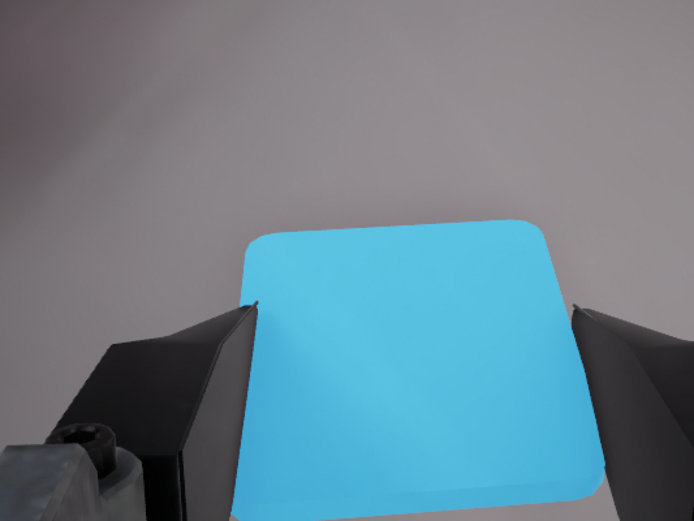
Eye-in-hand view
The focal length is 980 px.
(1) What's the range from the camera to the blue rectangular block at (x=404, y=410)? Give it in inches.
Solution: roughly 5.0 inches
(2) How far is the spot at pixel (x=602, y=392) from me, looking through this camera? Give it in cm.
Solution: roughly 12.0 centimetres
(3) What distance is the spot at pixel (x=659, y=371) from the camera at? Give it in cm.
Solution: roughly 10.0 centimetres
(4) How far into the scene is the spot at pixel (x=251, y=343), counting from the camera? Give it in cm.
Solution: roughly 13.5 centimetres
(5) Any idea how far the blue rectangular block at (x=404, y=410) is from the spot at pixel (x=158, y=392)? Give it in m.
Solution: roughly 0.040 metres
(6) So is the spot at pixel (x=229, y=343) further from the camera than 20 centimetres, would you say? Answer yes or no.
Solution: no
